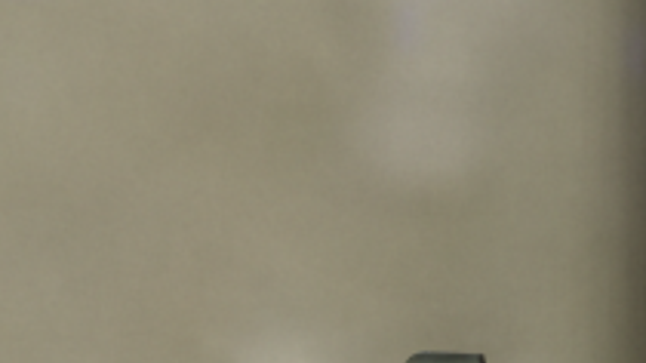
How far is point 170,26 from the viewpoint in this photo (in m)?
0.190

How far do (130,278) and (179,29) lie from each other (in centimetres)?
2.8

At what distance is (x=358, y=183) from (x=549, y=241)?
0.84 inches

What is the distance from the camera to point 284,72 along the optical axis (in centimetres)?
19.1

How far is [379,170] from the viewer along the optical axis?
19.4 cm

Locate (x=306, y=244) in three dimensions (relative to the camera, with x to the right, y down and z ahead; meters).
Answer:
(-0.002, 0.007, 0.196)

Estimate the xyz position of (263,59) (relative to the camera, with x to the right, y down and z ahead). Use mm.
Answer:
(-6, -12, 190)

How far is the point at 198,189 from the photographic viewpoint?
0.639 feet

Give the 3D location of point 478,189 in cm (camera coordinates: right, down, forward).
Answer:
(1.6, 0.1, 19.4)

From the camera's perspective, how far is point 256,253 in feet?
0.646

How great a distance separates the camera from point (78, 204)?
0.196 meters

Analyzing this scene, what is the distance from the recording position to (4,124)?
7.62 inches

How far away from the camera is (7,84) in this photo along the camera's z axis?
0.192m

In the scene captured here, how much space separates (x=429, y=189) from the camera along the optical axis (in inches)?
7.64

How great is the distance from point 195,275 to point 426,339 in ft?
0.085
